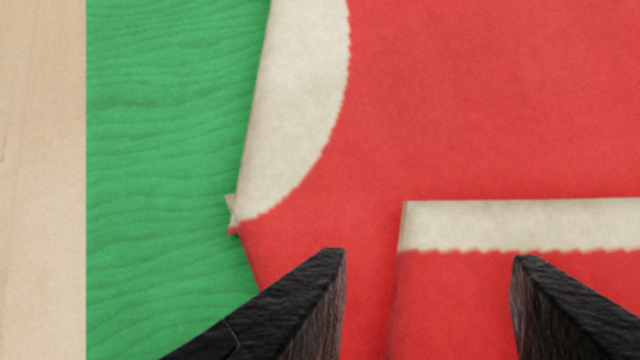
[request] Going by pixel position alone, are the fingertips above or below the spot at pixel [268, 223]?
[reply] The fingertips appear below the spot at pixel [268, 223] in the picture.
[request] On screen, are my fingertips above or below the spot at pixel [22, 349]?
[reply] The fingertips appear above the spot at pixel [22, 349] in the 2D image.
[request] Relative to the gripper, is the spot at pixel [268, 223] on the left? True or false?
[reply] True
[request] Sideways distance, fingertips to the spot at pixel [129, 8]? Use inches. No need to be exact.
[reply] I'd say 4 inches to the left.
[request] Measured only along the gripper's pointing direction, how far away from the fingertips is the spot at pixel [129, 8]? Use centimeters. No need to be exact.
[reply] 10 centimeters along the approach axis.
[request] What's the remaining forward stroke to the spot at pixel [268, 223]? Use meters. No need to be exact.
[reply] Around 0.03 meters forward.
